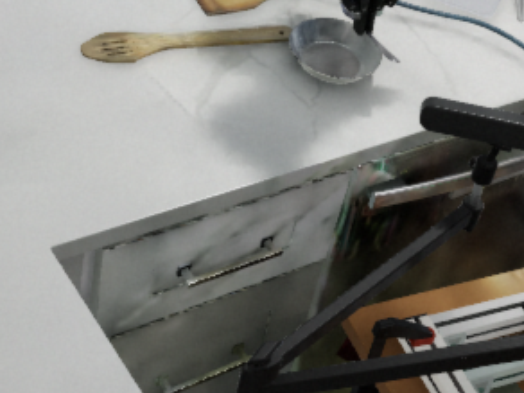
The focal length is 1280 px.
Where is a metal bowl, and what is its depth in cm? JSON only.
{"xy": [361, 56], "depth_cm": 182.1}
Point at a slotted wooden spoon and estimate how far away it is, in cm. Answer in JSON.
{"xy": [104, 47], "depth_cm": 171.2}
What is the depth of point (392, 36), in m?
1.873
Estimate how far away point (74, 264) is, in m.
1.566
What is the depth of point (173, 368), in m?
1.848
